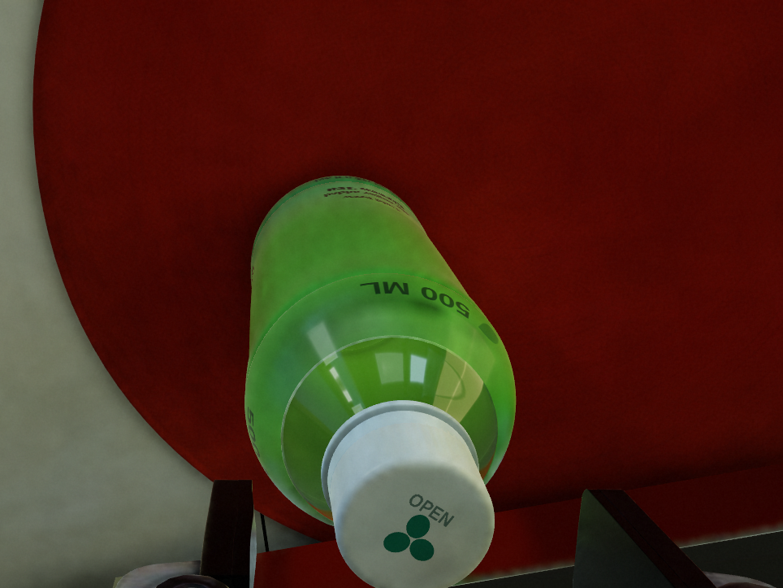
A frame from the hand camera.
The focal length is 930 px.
left or right from the jaws to the green bottle near column 326, row 376: left
pixel column 607, row 327 sideways correction: right: 11.2 centimetres
the green bottle near column 326, row 376 up/down from approach axis (gripper frame): up: 1.8 centimetres
pixel column 53, row 366 lateral displacement from the gripper axis: left: 11.6 centimetres
pixel column 53, row 366 offset from the jaw tips along pointing direction: 21.5 centimetres
TCP advance needed to reach the green bottle near column 326, row 376: 3.5 centimetres
